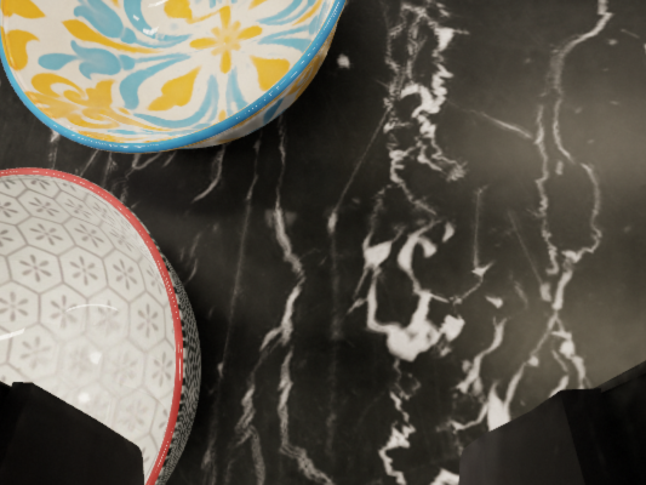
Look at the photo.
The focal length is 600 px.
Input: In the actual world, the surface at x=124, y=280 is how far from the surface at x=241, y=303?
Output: Approx. 4.1 centimeters.
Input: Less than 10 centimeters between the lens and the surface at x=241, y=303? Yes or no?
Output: No.
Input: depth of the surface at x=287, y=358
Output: Approx. 20.0 centimeters.
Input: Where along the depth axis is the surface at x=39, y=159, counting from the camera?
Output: Approx. 24.7 centimeters.
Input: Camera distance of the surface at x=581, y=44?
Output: Approx. 19.9 centimeters.
